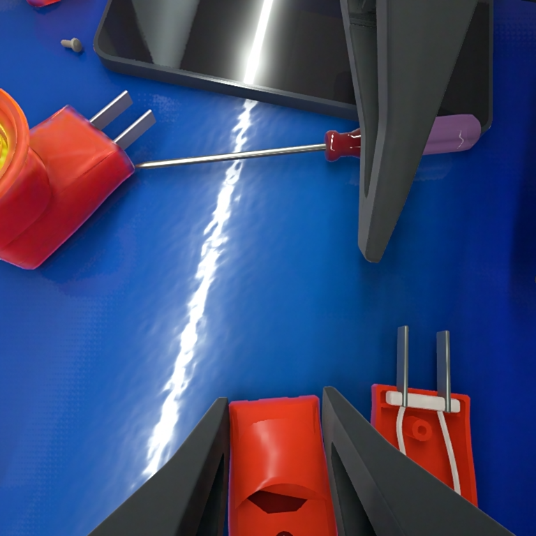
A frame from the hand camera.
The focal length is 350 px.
is it lined up with the red lamp socket located at (x=62, y=188) within 0.04m or not
Write 1 for yes and 0 for no. Answer: 0
tool tip to the red handled screwdriver located at (x=347, y=147), in tool frame
[metres] Leave out the unit. Count left and up and forward as positive. Answer: [-0.028, +0.071, +0.055]
Tell me how much farther the gripper must advance to line up with the red lamp socket located at (x=62, y=188). [metres] Leave out the unit. Answer: 0.032
